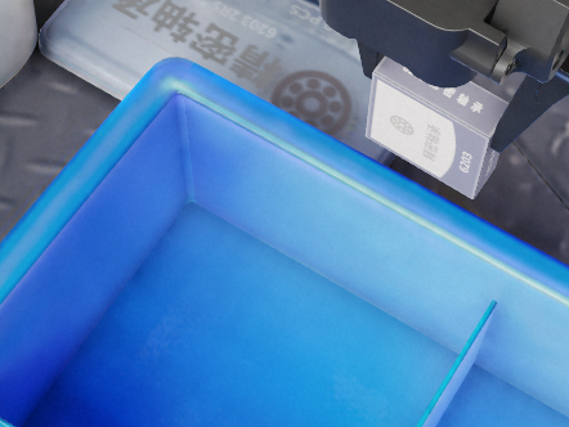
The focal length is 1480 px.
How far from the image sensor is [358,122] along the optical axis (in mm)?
660

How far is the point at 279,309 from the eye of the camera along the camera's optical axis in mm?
630

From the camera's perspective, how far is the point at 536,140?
66.4 cm

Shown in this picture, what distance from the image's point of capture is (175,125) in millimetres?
588

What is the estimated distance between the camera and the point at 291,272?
637mm

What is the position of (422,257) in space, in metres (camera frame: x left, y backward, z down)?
(-0.053, -0.567, 0.017)

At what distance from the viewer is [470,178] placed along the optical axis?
0.505 metres

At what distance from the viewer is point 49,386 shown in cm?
61.3

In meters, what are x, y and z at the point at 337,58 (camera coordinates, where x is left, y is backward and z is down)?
(-0.024, -0.674, -0.071)

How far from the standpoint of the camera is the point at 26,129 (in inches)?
26.34

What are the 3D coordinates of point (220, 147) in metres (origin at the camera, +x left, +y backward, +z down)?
(0.025, -0.588, -0.026)

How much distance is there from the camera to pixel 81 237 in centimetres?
56.4
